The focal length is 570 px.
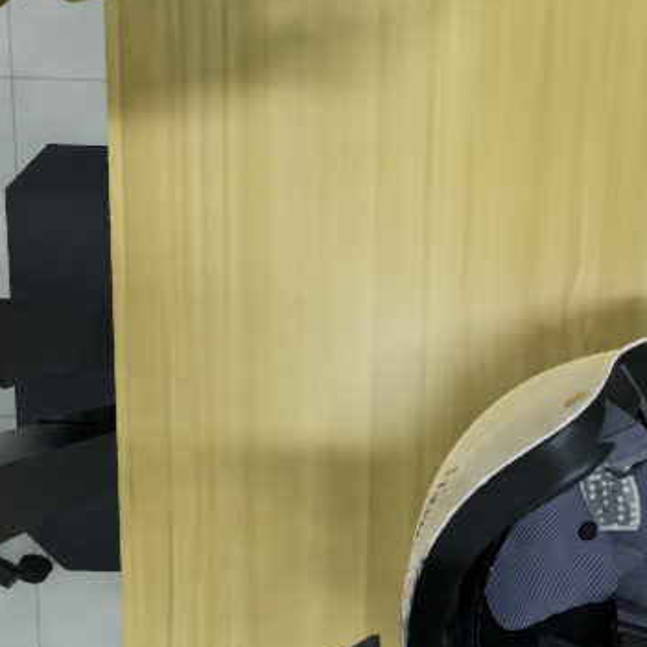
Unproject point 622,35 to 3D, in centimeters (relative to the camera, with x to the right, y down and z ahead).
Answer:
(16.2, -15.4, 31.0)

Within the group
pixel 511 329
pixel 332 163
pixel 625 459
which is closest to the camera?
pixel 625 459

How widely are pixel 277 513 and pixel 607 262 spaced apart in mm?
238

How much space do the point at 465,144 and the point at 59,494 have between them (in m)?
0.339

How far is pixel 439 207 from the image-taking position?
0.324 m

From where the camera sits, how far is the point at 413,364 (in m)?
0.324

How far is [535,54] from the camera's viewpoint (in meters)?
0.318

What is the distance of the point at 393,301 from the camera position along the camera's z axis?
327 millimetres

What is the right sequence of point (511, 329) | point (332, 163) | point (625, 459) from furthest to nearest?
point (332, 163) → point (511, 329) → point (625, 459)

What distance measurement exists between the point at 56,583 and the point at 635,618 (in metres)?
1.181

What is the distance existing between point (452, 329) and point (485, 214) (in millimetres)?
65

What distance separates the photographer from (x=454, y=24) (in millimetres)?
326

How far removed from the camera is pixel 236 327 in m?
0.342

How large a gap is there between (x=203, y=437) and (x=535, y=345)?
0.650 ft

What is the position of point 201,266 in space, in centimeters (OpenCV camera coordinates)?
(-6.5, -2.9, 34.6)

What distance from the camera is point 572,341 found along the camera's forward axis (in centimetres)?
30.9

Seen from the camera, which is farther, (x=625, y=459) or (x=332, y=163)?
(x=332, y=163)

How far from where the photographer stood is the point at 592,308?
0.307 metres

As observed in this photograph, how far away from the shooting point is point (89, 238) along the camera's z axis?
2.921 ft

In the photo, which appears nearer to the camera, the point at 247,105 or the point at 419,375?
the point at 419,375

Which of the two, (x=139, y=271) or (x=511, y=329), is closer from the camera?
(x=511, y=329)

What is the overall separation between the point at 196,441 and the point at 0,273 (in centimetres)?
99.0

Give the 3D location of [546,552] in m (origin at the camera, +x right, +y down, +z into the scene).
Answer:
(0.116, 0.119, 0.271)
